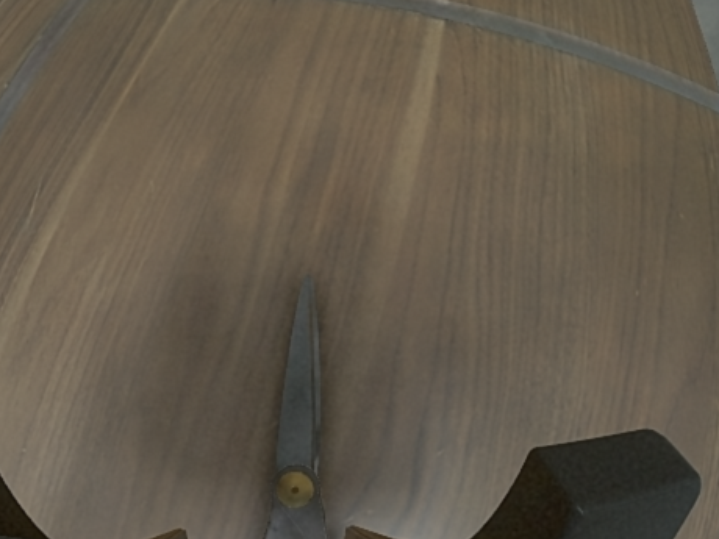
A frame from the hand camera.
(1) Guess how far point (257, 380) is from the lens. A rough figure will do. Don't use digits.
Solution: twenty-two centimetres
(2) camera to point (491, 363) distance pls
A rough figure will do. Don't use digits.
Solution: twenty-two centimetres
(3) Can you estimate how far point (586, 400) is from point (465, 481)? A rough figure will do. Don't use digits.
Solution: seven centimetres
